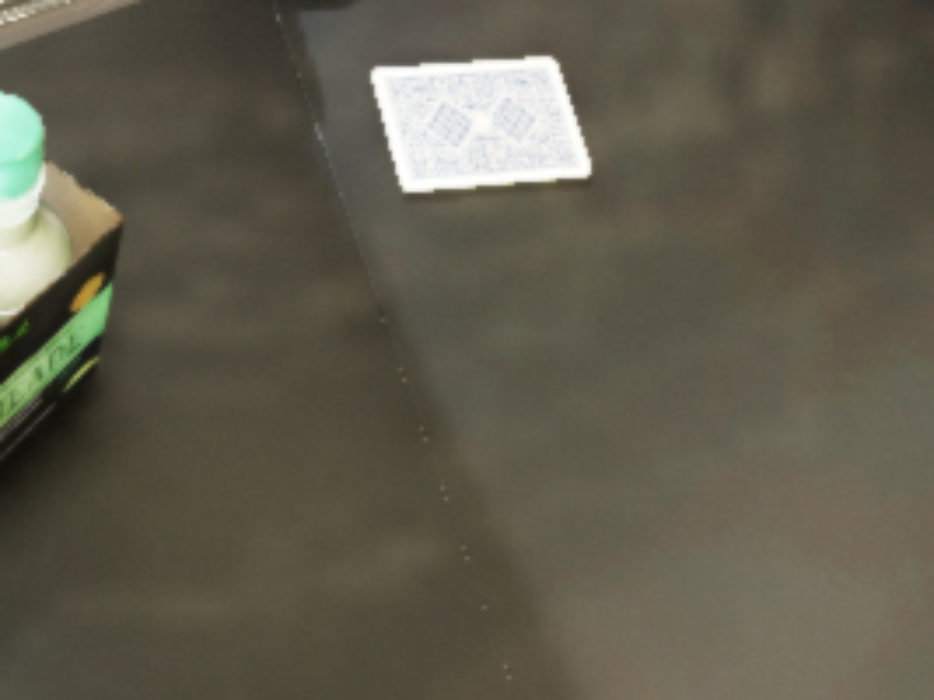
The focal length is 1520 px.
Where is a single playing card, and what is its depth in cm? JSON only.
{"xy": [522, 96], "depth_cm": 67.7}
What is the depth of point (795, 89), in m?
0.710
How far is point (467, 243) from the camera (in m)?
0.643
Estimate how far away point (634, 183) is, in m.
0.671
